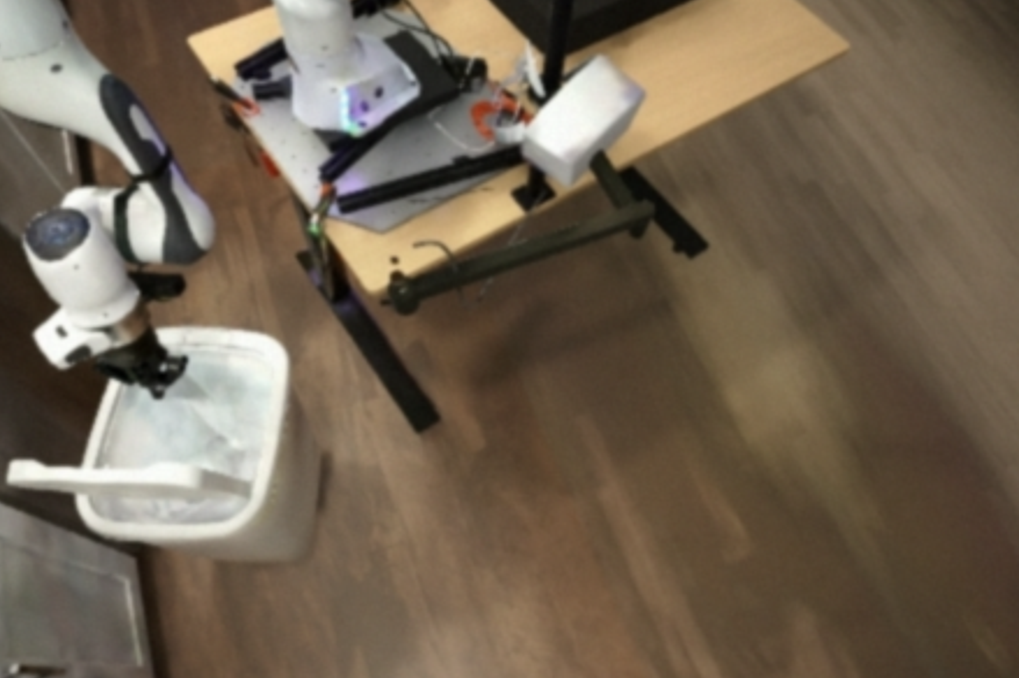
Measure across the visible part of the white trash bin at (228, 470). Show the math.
Actual size ≈ 39.5 cm
Opposite edges: (151, 545), (195, 327)
Size in pixels = √((195 − 151)² + (545 − 327)²) = 222 px
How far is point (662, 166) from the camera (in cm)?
239.7
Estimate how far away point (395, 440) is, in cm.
183.1
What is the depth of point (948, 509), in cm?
191.1
